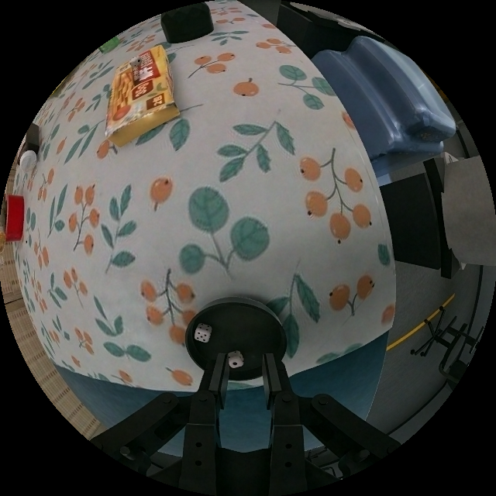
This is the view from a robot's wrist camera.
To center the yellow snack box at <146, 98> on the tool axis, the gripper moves 9.1 cm to the left and 22.0 cm up.
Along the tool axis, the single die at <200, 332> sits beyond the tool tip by 2.2 cm.
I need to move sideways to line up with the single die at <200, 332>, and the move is 3.6 cm to the left.
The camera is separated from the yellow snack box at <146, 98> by 9.5 cm.
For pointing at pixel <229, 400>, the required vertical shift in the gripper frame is down.
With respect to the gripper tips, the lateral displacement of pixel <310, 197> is 5.2 cm to the right.
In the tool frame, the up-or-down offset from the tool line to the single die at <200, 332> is 1.7 cm up.
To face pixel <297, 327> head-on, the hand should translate 4.6 cm to the right and 1.1 cm up.
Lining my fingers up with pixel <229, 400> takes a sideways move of 2.1 cm to the left.
